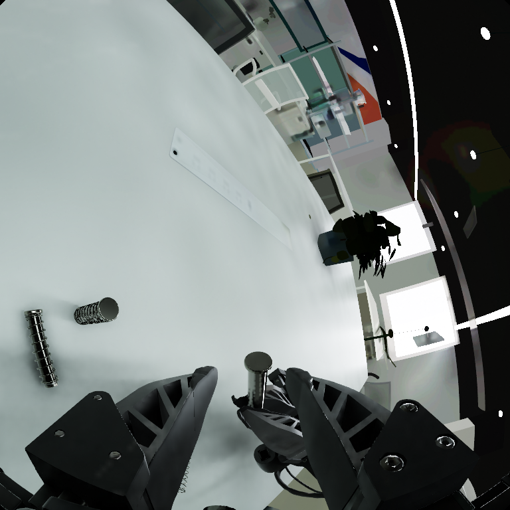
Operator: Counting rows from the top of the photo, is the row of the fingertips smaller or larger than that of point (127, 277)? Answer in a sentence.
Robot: The row number is larger for the fingertips.
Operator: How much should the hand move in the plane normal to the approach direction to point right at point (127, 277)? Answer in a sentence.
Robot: Aligning the claw with point (127, 277) in the tool frame takes 128 mm left and 40 mm up.
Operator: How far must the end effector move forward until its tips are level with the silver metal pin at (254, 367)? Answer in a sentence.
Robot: The approach depth from the fingertips to the silver metal pin at (254, 367) is about 17 mm.
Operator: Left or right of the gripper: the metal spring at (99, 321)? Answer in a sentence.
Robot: The metal spring at (99, 321) is positioned to the gripper's left.
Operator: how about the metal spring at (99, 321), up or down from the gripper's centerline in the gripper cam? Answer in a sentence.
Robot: Pointing the TCP at the metal spring at (99, 321) means moving it in the image up.
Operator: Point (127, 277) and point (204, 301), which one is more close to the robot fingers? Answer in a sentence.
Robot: When point (127, 277) and point (204, 301) are compared by distance to the fingertips, the closer is point (127, 277).
